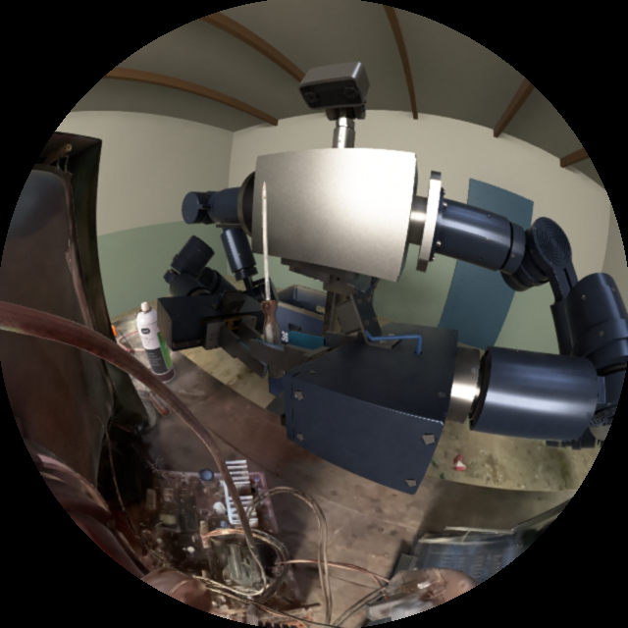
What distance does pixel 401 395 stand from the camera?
0.08 meters

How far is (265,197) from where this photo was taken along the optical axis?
8.48 inches

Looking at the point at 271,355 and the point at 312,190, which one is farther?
the point at 312,190

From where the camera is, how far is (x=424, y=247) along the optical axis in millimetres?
279

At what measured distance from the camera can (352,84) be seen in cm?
20.4

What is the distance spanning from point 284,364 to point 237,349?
90 millimetres

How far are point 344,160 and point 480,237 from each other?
242 millimetres

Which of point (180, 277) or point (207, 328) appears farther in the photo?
point (180, 277)

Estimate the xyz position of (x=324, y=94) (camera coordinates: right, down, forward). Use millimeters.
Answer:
(18, -376, 240)

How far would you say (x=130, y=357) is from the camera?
0.152ft

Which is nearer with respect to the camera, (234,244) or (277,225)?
(277,225)

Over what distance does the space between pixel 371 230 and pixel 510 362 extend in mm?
271

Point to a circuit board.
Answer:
(205, 523)

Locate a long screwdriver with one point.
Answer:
(269, 309)

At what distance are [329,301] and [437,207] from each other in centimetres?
45.2

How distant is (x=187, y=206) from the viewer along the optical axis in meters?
0.48

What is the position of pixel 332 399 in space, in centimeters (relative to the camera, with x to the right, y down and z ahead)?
(0.7, 3.5, 8.4)

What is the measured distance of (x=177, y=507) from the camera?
16.9 cm

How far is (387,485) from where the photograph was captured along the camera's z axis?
0.07 m
